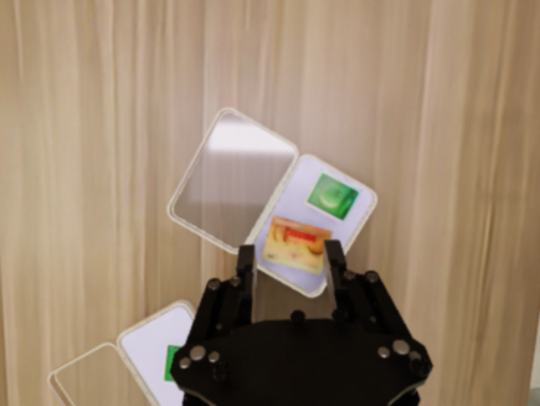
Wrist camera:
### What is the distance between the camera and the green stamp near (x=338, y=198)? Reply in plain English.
The green stamp near (x=338, y=198) is at a depth of 218 mm.

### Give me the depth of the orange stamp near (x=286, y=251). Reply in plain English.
From the look of it, the orange stamp near (x=286, y=251) is 221 mm from the camera.

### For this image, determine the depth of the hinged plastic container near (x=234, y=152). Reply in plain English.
The hinged plastic container near (x=234, y=152) lies at roughly 225 mm from the camera.

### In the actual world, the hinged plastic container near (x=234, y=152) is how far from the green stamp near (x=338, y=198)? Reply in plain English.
As the crow flies, the hinged plastic container near (x=234, y=152) to the green stamp near (x=338, y=198) is 73 mm.

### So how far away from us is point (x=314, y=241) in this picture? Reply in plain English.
The z-distance from the camera to point (x=314, y=241) is 220 mm.

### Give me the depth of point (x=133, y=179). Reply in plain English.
From where the picture was taken, point (x=133, y=179) is about 229 mm away.

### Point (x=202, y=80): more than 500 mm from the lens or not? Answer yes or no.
no

